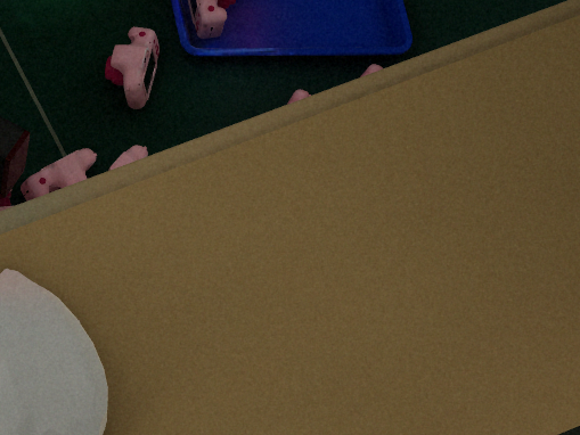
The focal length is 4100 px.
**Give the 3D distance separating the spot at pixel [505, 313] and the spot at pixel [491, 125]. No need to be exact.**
0.2 m.

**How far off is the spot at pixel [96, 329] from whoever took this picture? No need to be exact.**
3.9 m.

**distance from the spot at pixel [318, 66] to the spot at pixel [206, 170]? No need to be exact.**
0.6 m.

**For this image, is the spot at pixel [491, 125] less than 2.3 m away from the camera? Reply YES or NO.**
NO.

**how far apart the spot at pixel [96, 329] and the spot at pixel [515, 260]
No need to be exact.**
0.4 m.

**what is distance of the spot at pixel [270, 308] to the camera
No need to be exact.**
3.9 m.

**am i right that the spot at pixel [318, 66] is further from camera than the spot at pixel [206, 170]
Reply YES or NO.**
YES.

